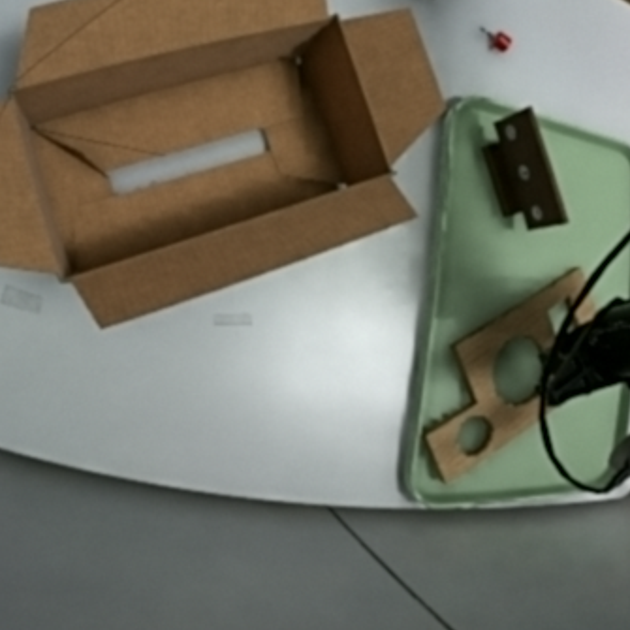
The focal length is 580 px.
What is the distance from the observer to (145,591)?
0.962ft

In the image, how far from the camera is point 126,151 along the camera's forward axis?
0.417 m

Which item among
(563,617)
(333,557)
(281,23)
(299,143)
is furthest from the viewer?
(299,143)

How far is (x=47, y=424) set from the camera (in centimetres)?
42.0

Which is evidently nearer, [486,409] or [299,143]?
[299,143]

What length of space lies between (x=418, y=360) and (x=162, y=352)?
21.5cm

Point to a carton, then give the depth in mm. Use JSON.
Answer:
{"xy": [356, 98], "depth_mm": 397}

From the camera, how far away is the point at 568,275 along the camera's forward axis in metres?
0.536

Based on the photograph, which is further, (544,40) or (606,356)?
(544,40)

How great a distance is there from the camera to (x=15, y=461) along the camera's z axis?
0.425m

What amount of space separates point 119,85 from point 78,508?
300 mm

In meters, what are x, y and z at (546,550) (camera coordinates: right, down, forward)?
(0.186, 0.207, 0.443)

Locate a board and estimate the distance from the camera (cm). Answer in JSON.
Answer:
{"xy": [474, 350], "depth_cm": 50.3}

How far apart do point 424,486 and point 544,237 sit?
0.861ft

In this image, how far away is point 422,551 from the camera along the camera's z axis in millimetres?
428

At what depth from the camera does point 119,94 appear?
393 mm

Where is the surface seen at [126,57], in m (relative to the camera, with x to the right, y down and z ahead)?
(-0.121, -0.156, 0.328)

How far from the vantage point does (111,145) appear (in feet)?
1.352

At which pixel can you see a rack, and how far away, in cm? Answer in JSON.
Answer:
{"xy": [523, 183], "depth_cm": 49.1}

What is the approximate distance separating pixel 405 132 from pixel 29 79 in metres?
0.253
